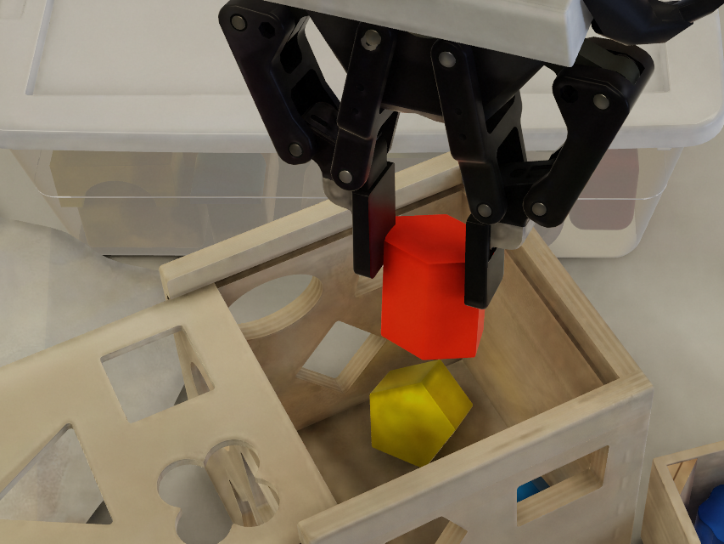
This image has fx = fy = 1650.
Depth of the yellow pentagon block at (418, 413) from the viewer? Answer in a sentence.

The distance between the lens and the yellow pentagon block at (418, 413) is 715 mm.

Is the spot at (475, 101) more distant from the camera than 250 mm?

yes

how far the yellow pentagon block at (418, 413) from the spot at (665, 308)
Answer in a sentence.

The segment joining the yellow pentagon block at (418, 413) and the spot at (665, 308) has a length of 153 mm.

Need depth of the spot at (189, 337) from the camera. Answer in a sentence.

From where the picture was taken, the spot at (189, 337) is about 638 mm away.

